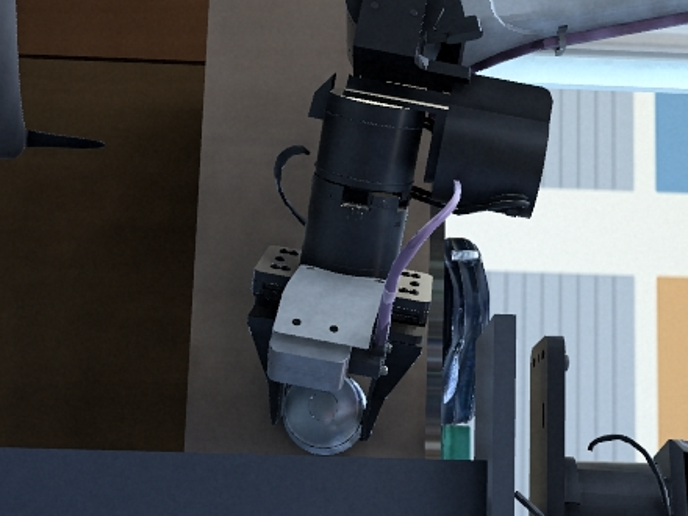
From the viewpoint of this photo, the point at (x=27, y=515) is 65.4 centimeters away.
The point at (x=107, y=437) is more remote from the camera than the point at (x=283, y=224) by 19.9 centimeters.
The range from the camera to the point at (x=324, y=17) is 83.1 centimeters.
